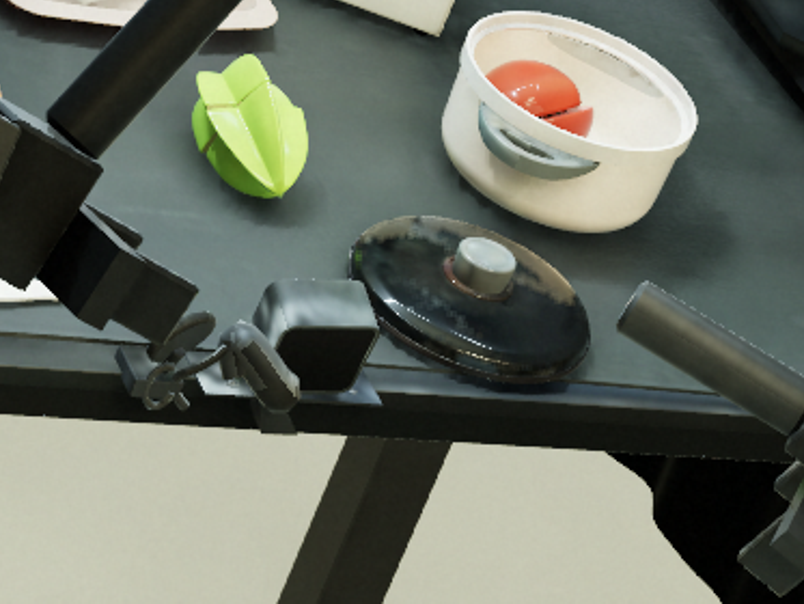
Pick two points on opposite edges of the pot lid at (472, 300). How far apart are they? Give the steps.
Actual span ~ 11.4 cm
Edges: (355, 241), (585, 357)
Span in the image = sqrt((585 - 355)**2 + (357 - 241)**2) = 258 px
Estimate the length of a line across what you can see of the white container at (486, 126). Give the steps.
Actual span ~ 10.8 cm
Edges: (457, 77), (670, 171)
Span in the image = sqrt((670 - 457)**2 + (171 - 77)**2) = 233 px
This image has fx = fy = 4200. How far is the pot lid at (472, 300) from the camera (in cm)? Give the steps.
Distance from the camera = focal length * actual span / span in the image = 4200 * 11.4 / 258 = 185.6 cm
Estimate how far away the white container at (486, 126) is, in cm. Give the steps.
Distance from the camera = focal length * actual span / span in the image = 4200 * 10.8 / 233 = 194.7 cm
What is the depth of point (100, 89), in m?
1.40
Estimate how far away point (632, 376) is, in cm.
187.0
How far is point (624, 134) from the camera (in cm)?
202.9
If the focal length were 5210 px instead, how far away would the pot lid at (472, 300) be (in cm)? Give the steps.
Distance from the camera = focal length * actual span / span in the image = 5210 * 11.4 / 258 = 230.2 cm
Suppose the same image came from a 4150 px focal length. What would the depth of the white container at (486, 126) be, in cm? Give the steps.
Distance from the camera = focal length * actual span / span in the image = 4150 * 10.8 / 233 = 192.4 cm
